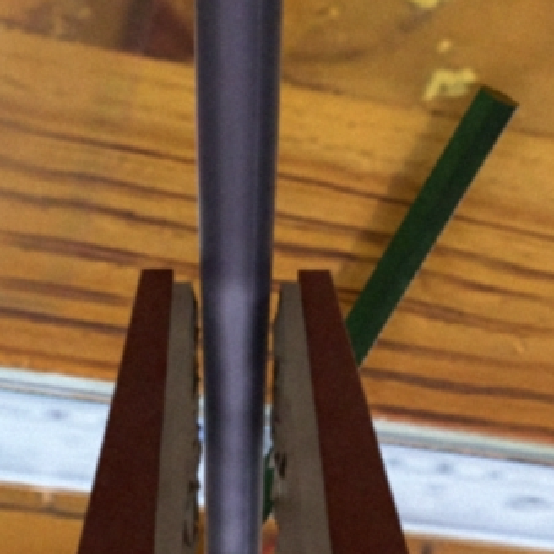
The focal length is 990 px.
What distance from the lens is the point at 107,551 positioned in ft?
0.245

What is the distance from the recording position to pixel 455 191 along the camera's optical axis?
0.553 feet

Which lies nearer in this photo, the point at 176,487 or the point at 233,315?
the point at 176,487

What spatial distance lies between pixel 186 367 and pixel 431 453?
125 mm

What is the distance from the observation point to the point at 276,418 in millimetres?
108

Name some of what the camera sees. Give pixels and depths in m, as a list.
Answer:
- green pencil (392, 269): 0.176 m
- purple pen (237, 173): 0.093 m

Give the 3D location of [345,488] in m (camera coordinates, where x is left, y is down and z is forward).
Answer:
(-0.005, 0.017, 0.081)

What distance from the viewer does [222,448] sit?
0.374 ft

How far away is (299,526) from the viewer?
7.9 cm

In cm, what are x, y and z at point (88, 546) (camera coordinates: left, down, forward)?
(1.4, 2.0, 7.5)

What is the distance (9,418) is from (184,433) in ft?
0.380

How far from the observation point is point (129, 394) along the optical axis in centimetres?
8.9

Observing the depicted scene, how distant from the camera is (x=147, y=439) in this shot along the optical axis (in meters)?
0.085

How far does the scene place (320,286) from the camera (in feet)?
0.343

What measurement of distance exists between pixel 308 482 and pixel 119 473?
0.051 ft
